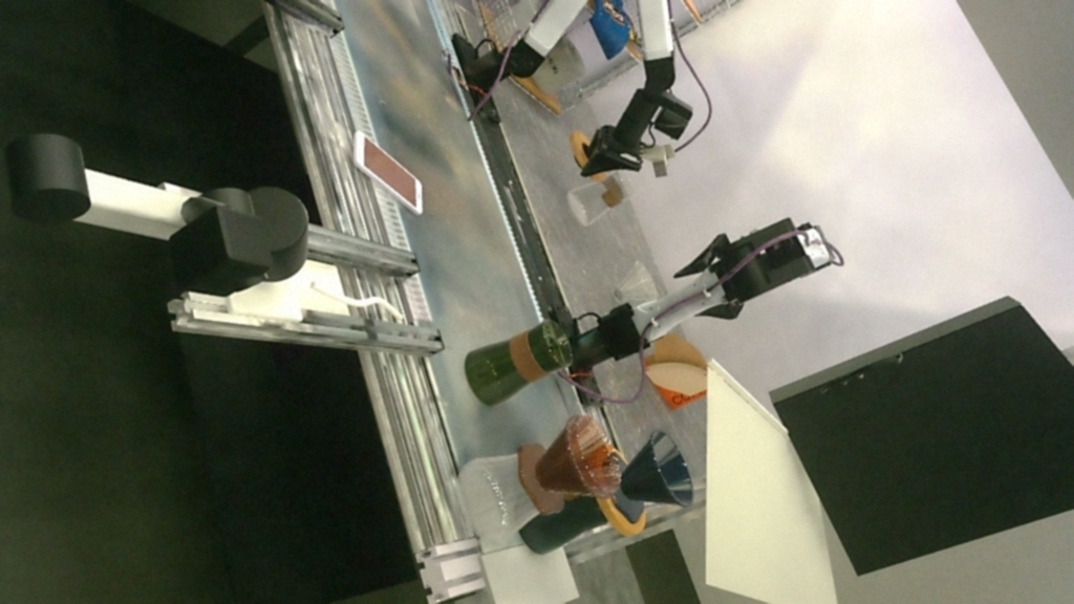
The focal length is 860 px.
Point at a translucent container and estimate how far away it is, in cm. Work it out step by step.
Location: (497, 494)
Opposite edges: (480, 458), (510, 537)
Apparent size = √((510 - 480)² + (537 - 458)²) = 85 px
Real size ≈ 10.4 cm
Depth = focal length · real size / apparent size = 860 · 10.4 / 85 = 105.2 cm
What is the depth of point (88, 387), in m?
1.580
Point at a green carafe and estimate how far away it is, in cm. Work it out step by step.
Location: (528, 358)
Opposite edges: (470, 386), (566, 337)
Apparent size = √((566 - 470)² + (386 - 337)²) = 108 px
Real size ≈ 15.4 cm
Depth = focal length · real size / apparent size = 860 · 15.4 / 108 = 122.6 cm
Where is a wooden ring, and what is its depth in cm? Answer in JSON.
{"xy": [621, 527], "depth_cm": 107.6}
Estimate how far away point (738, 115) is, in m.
2.301
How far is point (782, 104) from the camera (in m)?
2.248
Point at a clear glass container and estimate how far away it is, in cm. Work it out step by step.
Location: (586, 195)
Opposite edges: (571, 212), (631, 182)
Apparent size = √((631 - 571)² + (212 - 182)²) = 67 px
Real size ≈ 15.4 cm
Depth = focal length · real size / apparent size = 860 · 15.4 / 67 = 197.7 cm
